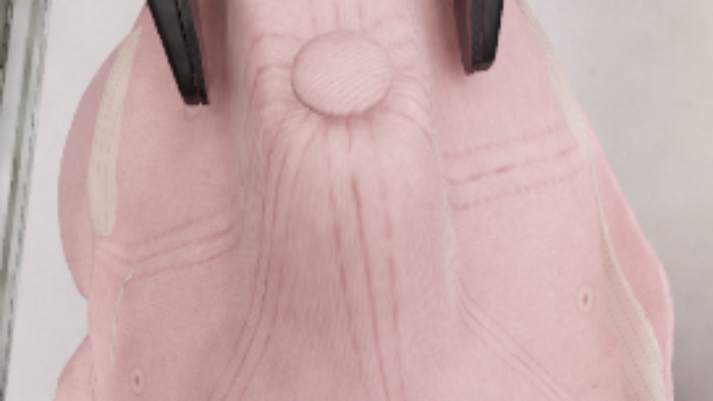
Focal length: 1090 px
[INFO] the surface at (263, 192) camera distance (centimetres): 17.0
[INFO] the surface at (564, 192) camera distance (centimetres): 25.3
[INFO] the surface at (95, 48) camera distance (centimetres): 59.9
[INFO] the surface at (190, 302) camera distance (centimetres): 22.2
[INFO] the surface at (373, 266) camera distance (centimetres): 16.2
[INFO] the surface at (190, 381) camera distance (centimetres): 21.4
[INFO] camera-to-surface at (308, 200) distance (centimetres): 16.0
